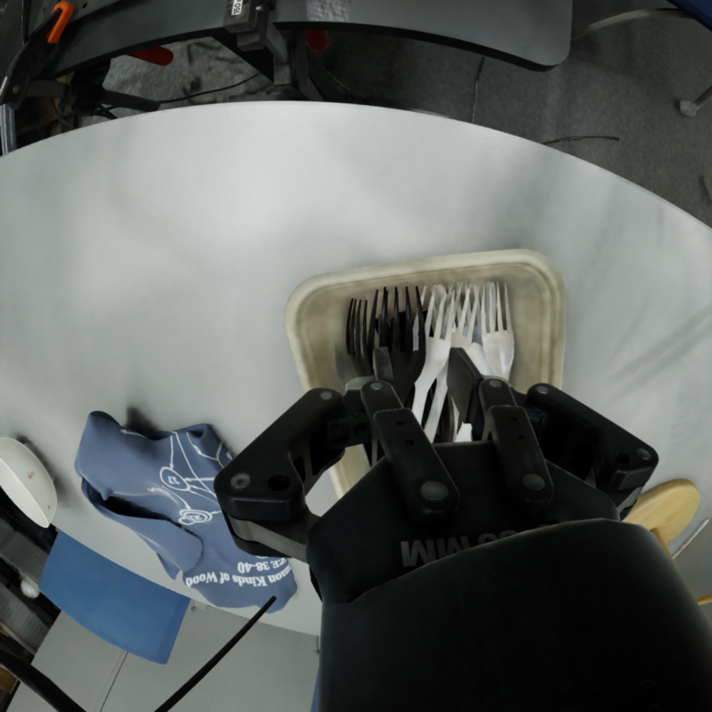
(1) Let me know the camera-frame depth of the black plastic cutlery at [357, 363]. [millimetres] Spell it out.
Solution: Two hundred twenty-one millimetres.
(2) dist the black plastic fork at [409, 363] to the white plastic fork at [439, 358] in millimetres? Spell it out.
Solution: Twenty-one millimetres.
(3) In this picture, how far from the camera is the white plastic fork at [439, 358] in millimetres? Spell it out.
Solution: Two hundred eleven millimetres.
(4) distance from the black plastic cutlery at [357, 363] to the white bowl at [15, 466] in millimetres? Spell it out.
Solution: Five hundred forty-three millimetres.
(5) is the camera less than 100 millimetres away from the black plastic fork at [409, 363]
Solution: No.
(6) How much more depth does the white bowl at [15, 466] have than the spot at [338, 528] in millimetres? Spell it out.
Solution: Two hundred fifty millimetres.
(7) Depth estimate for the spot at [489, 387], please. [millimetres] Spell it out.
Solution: One hundred twenty-three millimetres.
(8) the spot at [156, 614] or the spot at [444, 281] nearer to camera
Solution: The spot at [444, 281].
